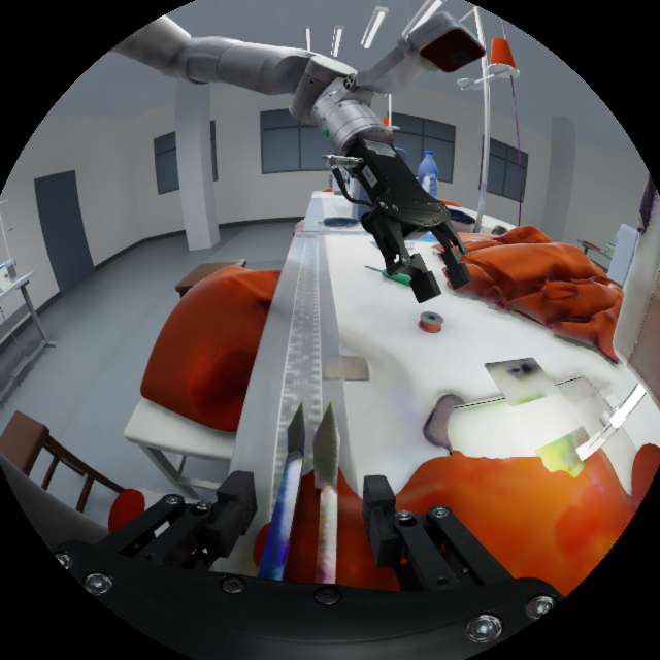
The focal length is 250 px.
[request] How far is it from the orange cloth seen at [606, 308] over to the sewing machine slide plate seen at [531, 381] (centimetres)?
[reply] 23.5 cm
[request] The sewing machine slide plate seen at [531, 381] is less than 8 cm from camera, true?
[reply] No
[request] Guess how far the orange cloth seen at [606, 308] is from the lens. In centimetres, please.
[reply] 17.9 cm
